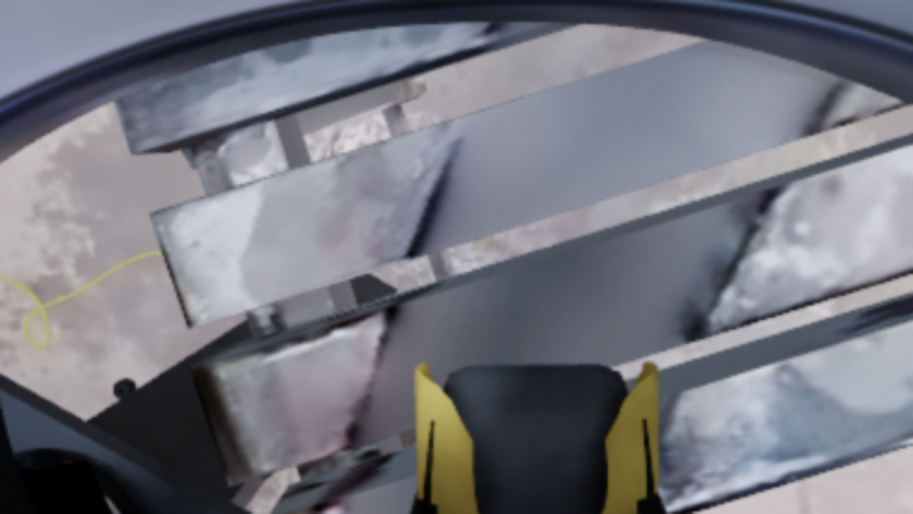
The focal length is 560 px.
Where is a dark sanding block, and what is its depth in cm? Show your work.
Pixel: (550, 488)
Edges: (438, 506), (636, 504)
Span in pixels = √((636 - 438)² + (506 - 504)²) = 198 px
Real span ≈ 4.9 cm
Distance = focal length · real span / span in pixels = 560 · 4.9 / 198 = 13.9 cm
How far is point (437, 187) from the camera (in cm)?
23.3
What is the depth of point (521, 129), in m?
0.232
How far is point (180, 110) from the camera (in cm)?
23.1
